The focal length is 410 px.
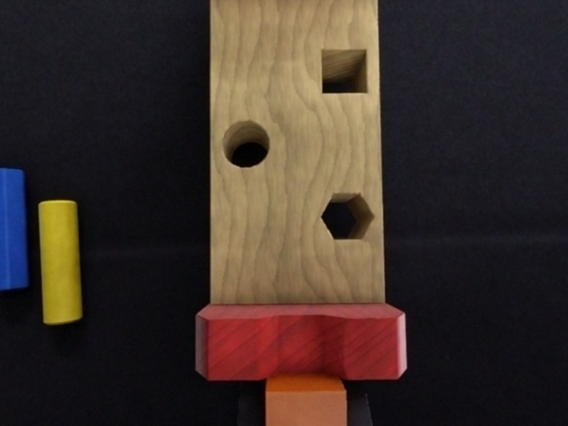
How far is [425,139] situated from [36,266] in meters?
0.195

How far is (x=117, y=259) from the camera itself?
191 millimetres

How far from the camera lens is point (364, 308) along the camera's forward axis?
125mm

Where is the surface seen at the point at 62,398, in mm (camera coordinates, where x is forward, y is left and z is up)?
(187, 103, -86)

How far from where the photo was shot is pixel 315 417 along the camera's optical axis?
100mm

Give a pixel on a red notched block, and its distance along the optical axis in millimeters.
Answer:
(249, 331), 108 millimeters

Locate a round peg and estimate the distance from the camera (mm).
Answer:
[54, 236], 176 mm

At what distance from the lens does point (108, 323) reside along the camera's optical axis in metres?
0.190

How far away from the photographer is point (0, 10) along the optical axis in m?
0.200

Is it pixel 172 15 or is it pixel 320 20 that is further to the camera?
pixel 172 15

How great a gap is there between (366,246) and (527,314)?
0.359ft

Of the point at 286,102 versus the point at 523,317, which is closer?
the point at 286,102

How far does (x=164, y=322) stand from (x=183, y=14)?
0.149 meters

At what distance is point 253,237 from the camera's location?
137 mm

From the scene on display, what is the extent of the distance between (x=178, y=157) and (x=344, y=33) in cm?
9.6

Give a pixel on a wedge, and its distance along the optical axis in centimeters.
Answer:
[284,410], 10.0 centimeters

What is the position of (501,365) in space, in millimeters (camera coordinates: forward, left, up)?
(191, -101, -71)

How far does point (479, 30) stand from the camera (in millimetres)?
203

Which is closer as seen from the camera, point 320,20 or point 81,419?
point 320,20

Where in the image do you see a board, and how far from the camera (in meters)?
(262, 57), 0.141 meters

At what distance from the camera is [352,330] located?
108 mm

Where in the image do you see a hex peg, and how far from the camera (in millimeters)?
(10, 207), 179 millimeters
